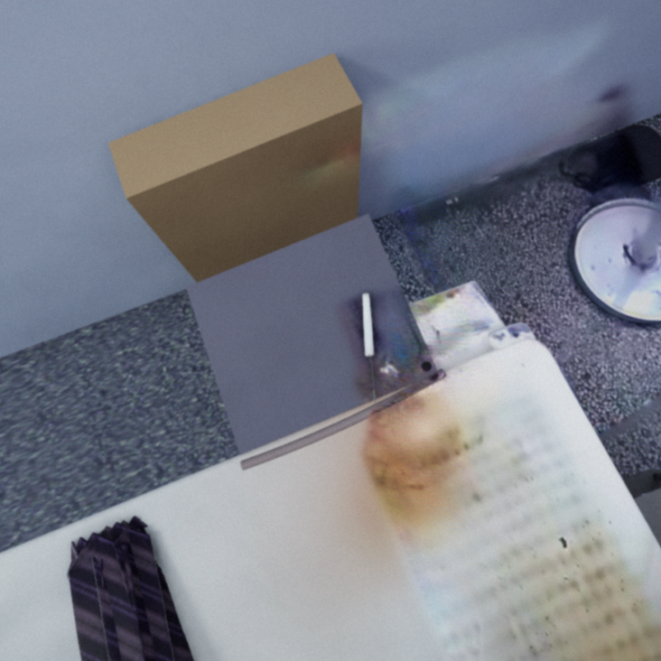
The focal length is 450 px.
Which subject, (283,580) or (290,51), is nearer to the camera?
(283,580)

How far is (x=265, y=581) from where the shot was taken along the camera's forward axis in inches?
23.38

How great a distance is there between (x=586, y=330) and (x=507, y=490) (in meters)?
1.197

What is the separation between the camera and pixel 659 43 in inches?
54.39

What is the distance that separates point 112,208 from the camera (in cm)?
116.0

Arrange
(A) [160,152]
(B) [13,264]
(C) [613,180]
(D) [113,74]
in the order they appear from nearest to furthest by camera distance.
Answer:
(D) [113,74], (A) [160,152], (B) [13,264], (C) [613,180]

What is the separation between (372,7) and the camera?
0.907 meters

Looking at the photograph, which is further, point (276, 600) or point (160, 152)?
point (160, 152)

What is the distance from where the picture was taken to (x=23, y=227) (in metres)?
1.103

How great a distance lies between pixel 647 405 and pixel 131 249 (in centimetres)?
172.2

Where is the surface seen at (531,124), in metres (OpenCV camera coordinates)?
(0.669, -0.692, 1.534)

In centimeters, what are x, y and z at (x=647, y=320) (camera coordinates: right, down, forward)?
(105.4, -3.5, 154.9)

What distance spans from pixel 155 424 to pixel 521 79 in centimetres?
158.8

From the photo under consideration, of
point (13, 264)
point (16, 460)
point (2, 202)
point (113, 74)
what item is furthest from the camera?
point (16, 460)

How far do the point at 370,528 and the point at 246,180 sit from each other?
2.474 feet

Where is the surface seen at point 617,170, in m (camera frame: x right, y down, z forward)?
(1.072, -0.603, 1.733)

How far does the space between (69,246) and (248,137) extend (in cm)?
66.8

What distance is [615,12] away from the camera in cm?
118.4

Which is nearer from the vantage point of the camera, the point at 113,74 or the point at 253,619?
the point at 253,619

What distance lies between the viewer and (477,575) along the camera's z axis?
58.4 centimetres

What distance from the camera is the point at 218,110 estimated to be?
37.15 inches

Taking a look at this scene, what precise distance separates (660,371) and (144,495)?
1637mm

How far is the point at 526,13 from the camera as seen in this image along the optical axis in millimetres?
1077
